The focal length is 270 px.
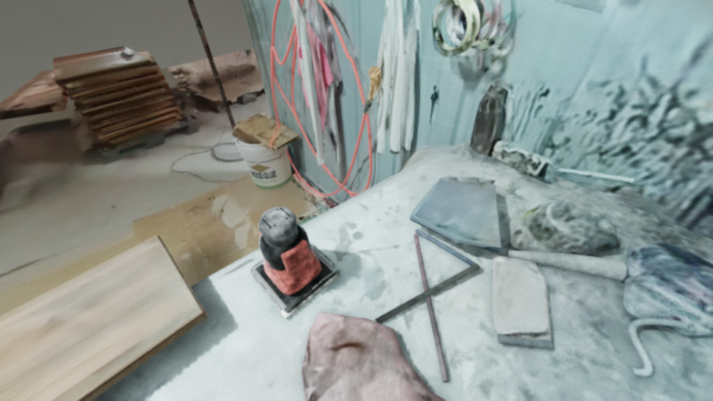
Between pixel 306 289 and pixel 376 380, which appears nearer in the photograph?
pixel 376 380

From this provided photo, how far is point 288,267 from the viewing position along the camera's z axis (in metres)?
0.368

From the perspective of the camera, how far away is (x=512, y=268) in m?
0.422

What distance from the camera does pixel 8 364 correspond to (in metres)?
0.310

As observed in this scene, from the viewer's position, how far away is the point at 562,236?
443 mm

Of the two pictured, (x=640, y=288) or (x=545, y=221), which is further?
(x=545, y=221)

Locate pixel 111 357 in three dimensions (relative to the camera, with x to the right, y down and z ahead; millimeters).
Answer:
(-282, 181, 313)

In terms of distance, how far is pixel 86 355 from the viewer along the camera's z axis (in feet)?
1.036

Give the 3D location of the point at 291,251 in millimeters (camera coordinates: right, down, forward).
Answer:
(-87, 67, 361)

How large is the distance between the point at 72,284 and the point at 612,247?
813 mm

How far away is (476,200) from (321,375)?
37.7cm

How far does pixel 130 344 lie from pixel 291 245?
216 mm

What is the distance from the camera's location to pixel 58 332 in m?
0.334

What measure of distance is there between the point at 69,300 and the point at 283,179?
1477 mm

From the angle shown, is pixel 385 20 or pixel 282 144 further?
pixel 282 144

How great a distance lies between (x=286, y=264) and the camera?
0.362m

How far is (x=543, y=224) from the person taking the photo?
45.9 centimetres
